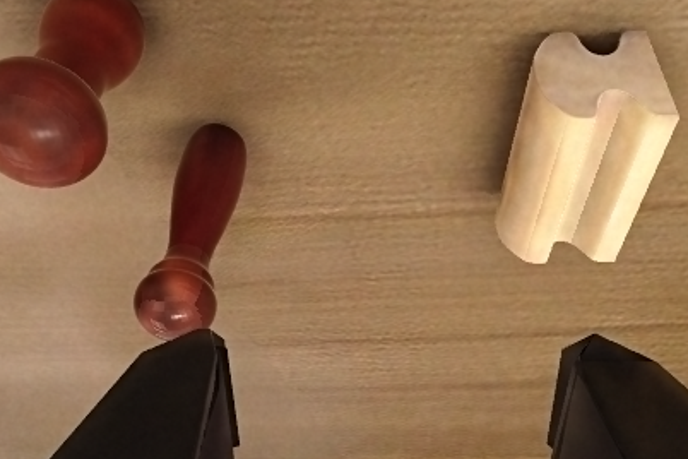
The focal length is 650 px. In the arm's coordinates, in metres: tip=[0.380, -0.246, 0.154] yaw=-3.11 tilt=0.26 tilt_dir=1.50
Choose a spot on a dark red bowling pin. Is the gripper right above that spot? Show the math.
Dark red bowling pin: pixel (216, 151)
Going straight down, the gripper lands at: (381, 42)
Gap right in the image: about -0.044 m
Gap up in the image: about -0.025 m
Image right, in the arm's axes = (cos(yaw), sin(yaw)) = (cos(-3.11), sin(-3.11)) = (-1.000, -0.032)
Image up, in the arm's axes = (-sin(yaw), cos(yaw)) = (0.032, -1.000)
Move = gap right * image right + gap up * image up = -0.044 * (-1.000, -0.032) + (-0.025) * (0.032, -1.000) = (0.043, 0.026) m
Goal = tip + move = (0.380, -0.246) + (0.043, 0.026) = (0.423, -0.220) m
Distance to move = sqrt(0.043^2 + 0.026^2) = 0.050 m
Lined up (within 0.02 m)? 0.050 >= 0.02, so no
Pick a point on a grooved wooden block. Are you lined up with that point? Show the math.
Grooved wooden block: pixel (630, 115)
Going straight down, the gripper lands at: (381, 42)
Gap right in the image: about 0.058 m
Gap up in the image: about -0.004 m
Image right, in the arm's axes = (cos(yaw), sin(yaw)) = (cos(-3.11), sin(-3.11)) = (-1.000, -0.032)
Image up, in the arm's axes = (-sin(yaw), cos(yaw)) = (0.032, -1.000)
Move = gap right * image right + gap up * image up = 0.058 * (-1.000, -0.032) + (-0.004) * (0.032, -1.000) = (-0.058, 0.002) m
Goal = tip + move = (0.380, -0.246) + (-0.058, 0.002) = (0.322, -0.244) m
Distance to move = sqrt((-0.058)^2 + 0.002^2) = 0.058 m
Lined up (within 0.02 m)? 0.058 >= 0.02, so no
